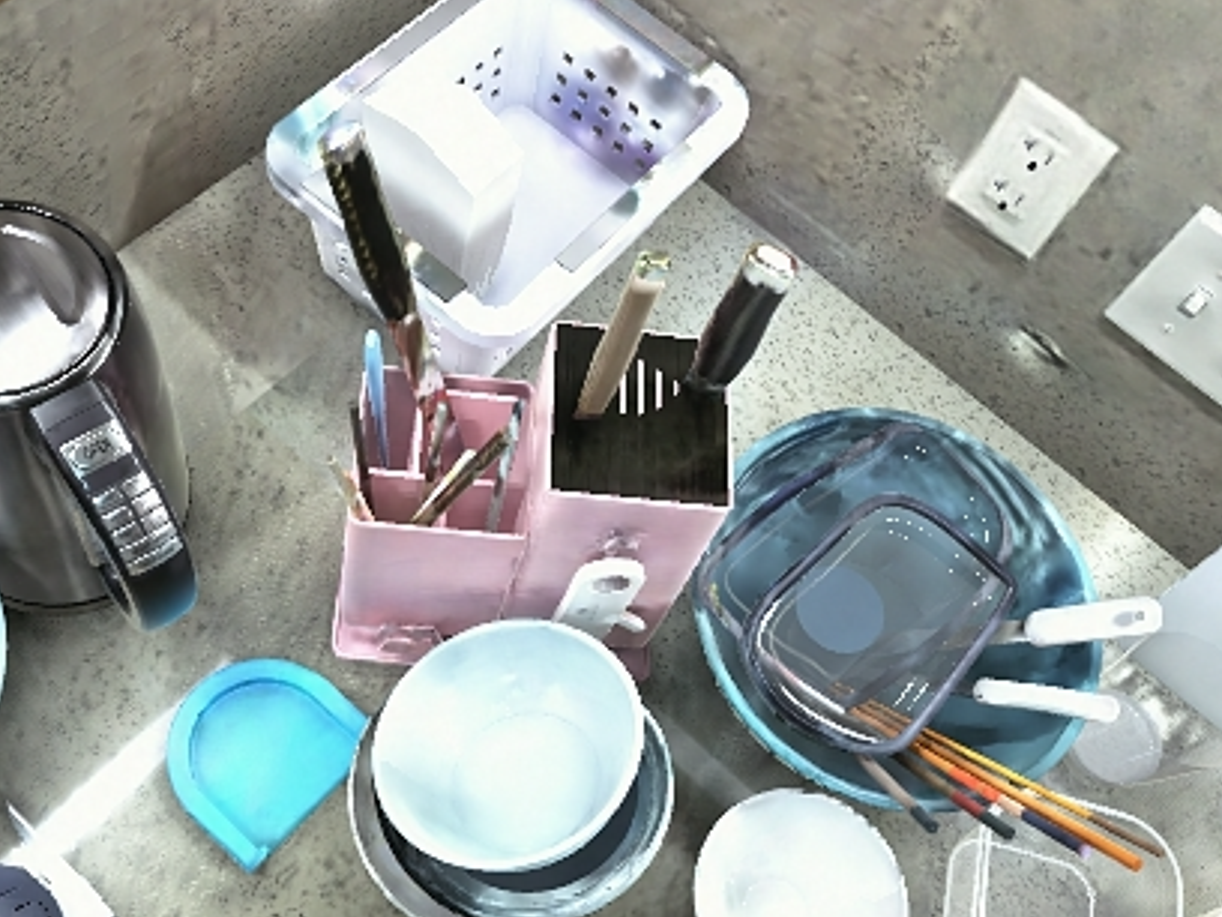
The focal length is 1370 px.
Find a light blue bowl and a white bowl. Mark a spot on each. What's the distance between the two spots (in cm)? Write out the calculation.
Light blue bowl: pixel (534, 726), depth ≈ 81.2 cm
White bowl: pixel (816, 891), depth ≈ 85.0 cm
Gap in the image plane ≈ 20.4 cm
Depth gap = 85.0 - 81.2 = 3.8 cm
Distance = √(gap in the image plane² + depth gap²) = √(20.4² + 3.8²) = 20.8 cm
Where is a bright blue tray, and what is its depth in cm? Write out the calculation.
Pixel: (238, 729)
Edge pixels: (188, 815), (323, 680)
Apparent size = √((323 - 188)² + (815 - 680)²) = 191 px
True size ≈ 11.1 cm
Depth = focal length · true size / apparent size = 1370 · 11.1 / 191 = 79.6 cm
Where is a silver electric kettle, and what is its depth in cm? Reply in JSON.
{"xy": [49, 498], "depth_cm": 72.3}
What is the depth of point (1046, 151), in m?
0.856
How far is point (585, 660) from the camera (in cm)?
78.8
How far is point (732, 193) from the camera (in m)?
1.079
